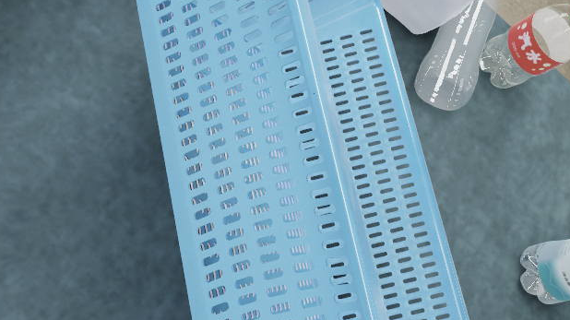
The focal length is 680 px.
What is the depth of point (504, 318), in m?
0.641
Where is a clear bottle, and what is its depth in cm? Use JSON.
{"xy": [464, 45], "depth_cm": 66.0}
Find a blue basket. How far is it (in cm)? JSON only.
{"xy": [335, 12], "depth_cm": 55.5}
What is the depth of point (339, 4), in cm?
55.2
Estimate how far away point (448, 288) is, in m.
0.499
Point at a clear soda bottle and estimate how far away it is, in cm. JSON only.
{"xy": [553, 25], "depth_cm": 65.2}
